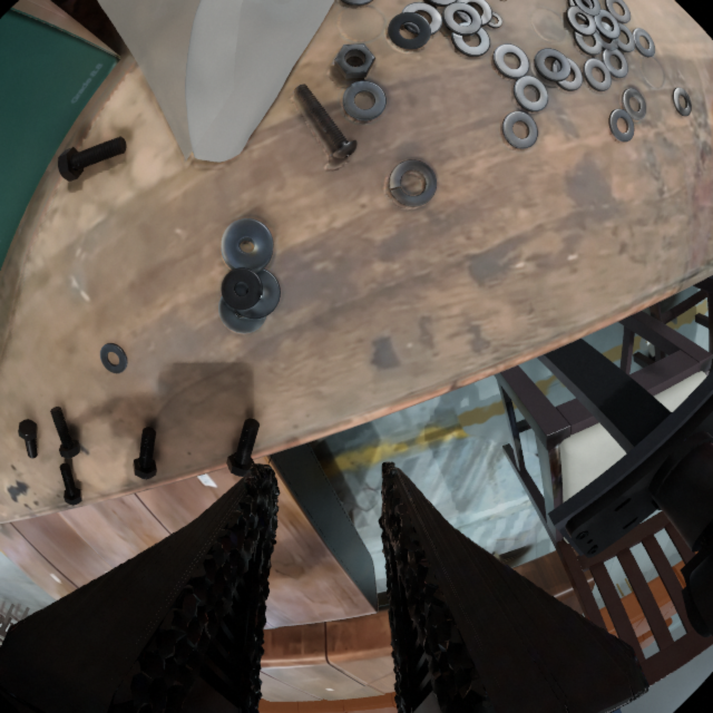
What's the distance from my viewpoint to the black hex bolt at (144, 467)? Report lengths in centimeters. 17.5 cm
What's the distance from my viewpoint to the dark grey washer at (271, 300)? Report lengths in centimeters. 14.7 cm
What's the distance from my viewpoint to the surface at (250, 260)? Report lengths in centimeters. 13.9 cm
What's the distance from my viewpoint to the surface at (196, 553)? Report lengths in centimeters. 5.0 cm
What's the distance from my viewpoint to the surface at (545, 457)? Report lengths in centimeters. 64.7 cm
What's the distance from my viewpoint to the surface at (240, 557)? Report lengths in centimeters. 6.2 cm
